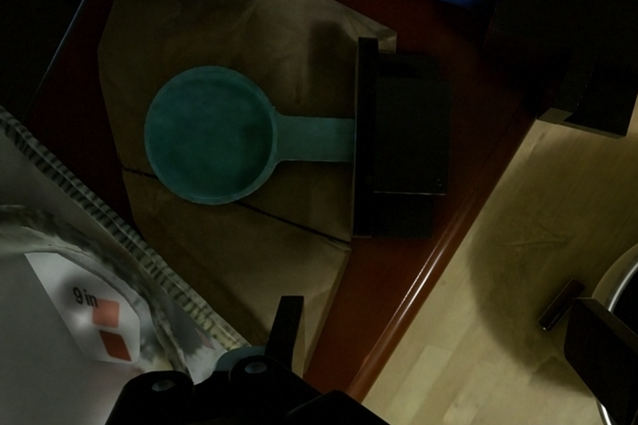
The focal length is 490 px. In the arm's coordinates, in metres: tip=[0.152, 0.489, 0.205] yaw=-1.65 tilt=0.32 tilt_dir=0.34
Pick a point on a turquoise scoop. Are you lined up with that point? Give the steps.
Turquoise scoop: at (403, 154)
Where the gripper would land: (420, 272)
Offset right in the image ≈ -0.011 m
Offset up in the image ≈ 0.061 m
Image right, in the arm's axes = (cos(yaw), sin(yaw)) = (cos(-1.65), sin(-1.65)) = (-0.079, -0.997)
Image up, in the arm's axes = (-sin(yaw), cos(yaw)) = (0.997, -0.079)
Move = offset right · image right + offset up · image up = -0.011 · (-0.079, -0.997) + 0.061 · (0.997, -0.079) = (0.062, 0.006) m
Target = tip + move = (0.152, 0.489) + (0.062, 0.006) = (0.214, 0.495) m
Length of the move = √(0.062² + 0.006²) = 0.062 m
Lined up (within 0.02 m)? 0.062 ≥ 0.02, so no
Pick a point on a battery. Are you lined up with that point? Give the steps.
Battery: at (548, 323)
Where the gripper would land: (420, 272)
Offset right in the image ≈ 0.115 m
Offset up in the image ≈ -0.056 m
Image right, in the arm's axes = (cos(yaw), sin(yaw)) = (cos(-1.65), sin(-1.65)) = (-0.079, -0.997)
Image up, in the arm's axes = (-sin(yaw), cos(yaw)) = (0.997, -0.079)
Move = offset right · image right + offset up · image up = 0.115 · (-0.079, -0.997) + (-0.056) · (0.997, -0.079) = (-0.065, -0.110) m
Target = tip + move = (0.152, 0.489) + (-0.065, -0.110) = (0.087, 0.379) m
Length of the move = √((-0.065)² + (-0.110)²) = 0.128 m
Lined up (within 0.02 m)? 0.128 ≥ 0.02, so no
